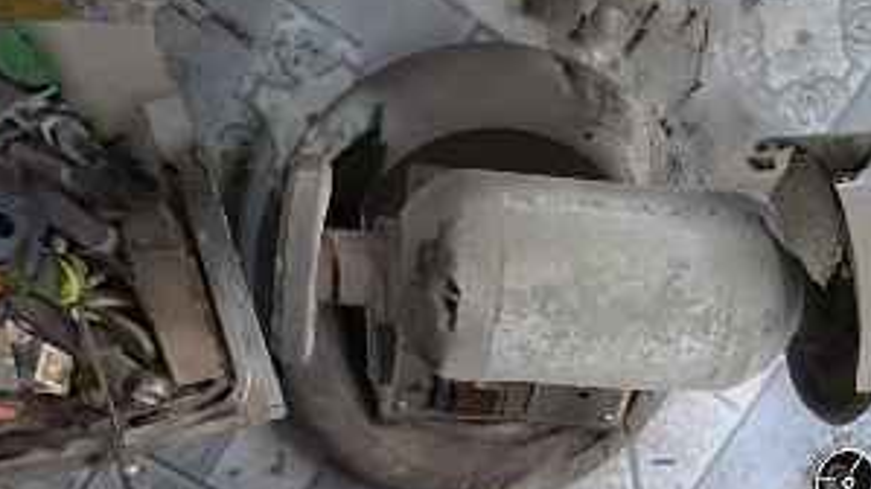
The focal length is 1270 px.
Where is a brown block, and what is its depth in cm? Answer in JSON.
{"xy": [164, 295], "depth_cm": 101.0}
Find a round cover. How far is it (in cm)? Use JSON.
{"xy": [849, 487], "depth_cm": 140.6}
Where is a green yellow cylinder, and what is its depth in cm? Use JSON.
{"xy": [59, 272], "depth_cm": 97.5}
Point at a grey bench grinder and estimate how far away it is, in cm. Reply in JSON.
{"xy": [866, 240], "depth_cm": 86.4}
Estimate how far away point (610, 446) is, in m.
1.28
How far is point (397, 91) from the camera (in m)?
1.14
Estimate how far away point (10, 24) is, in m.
0.96
